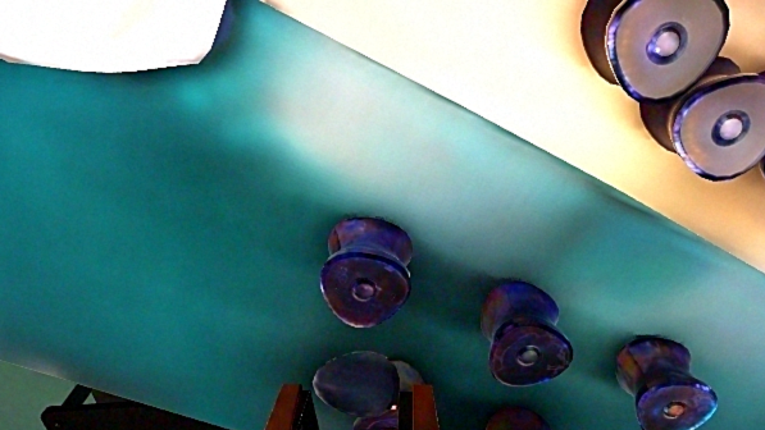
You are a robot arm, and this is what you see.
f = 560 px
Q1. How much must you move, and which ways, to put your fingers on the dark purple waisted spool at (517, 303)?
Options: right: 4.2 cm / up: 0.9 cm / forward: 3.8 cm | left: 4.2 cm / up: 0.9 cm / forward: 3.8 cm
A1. right: 4.2 cm / up: 0.9 cm / forward: 3.8 cm

